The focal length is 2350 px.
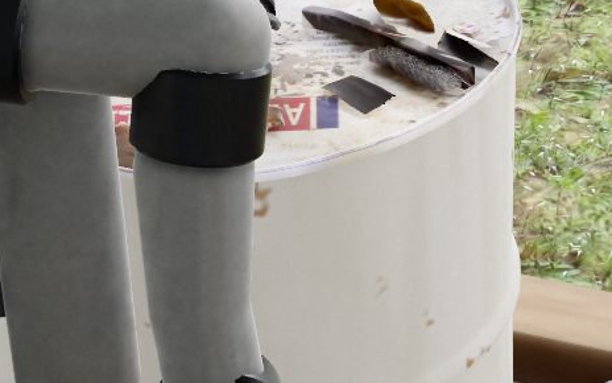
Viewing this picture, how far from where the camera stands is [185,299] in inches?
59.63

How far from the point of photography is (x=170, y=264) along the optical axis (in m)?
1.508

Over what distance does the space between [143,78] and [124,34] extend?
0.030m

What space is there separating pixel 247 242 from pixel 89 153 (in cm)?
17.6

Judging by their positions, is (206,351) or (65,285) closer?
(206,351)

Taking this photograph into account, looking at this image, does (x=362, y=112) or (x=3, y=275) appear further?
(x=362, y=112)

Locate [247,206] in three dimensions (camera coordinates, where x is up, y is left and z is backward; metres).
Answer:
(-0.010, 0.038, -1.512)

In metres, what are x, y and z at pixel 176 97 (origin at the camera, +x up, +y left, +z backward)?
(0.059, 0.081, -1.464)

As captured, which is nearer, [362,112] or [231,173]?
[231,173]

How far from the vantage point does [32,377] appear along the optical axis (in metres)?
1.733

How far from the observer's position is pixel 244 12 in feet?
4.811

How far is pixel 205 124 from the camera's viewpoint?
1.468 m

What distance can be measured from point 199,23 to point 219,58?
0.025m

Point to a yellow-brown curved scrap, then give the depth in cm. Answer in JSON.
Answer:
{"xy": [396, 9], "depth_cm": 233.2}

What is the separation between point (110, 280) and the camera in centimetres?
169.9

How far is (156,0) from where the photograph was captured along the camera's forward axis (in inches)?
57.62

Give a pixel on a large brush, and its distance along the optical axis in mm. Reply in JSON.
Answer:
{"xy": [376, 36], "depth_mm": 2296}

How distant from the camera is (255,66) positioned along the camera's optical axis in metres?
1.476

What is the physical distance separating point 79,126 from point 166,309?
175 millimetres
